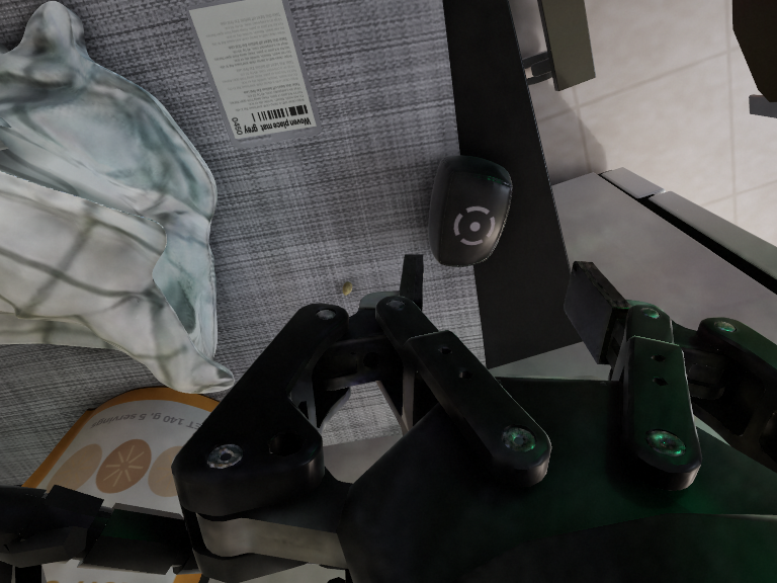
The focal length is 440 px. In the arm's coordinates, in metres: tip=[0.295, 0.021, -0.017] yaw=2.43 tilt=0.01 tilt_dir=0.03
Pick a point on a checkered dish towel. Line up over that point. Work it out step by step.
Checkered dish towel: at (16, 231)
Spot straight below the gripper: (478, 227)
Gap right in the picture ~ -0.202 m
Gap up in the picture ~ -0.001 m
Picture right, in the arm's axes = (cos(yaw), sin(yaw)) = (cos(2.43), sin(2.43)) = (-0.757, 0.653)
Picture up, in the arm's axes = (-sin(yaw), cos(yaw)) = (-0.653, -0.757)
Move = gap right * picture right + gap up * picture up = -0.202 * (-0.757, 0.653) + (-0.001) * (-0.653, -0.757) = (0.154, -0.131) m
Target = tip + move = (0.295, 0.021) + (0.154, -0.131) = (0.449, -0.110) m
Distance to move = sqrt(0.154**2 + (-0.131)**2) = 0.202 m
Lined up before moving (within 0.02 m)? 0.202 >= 0.02, so no
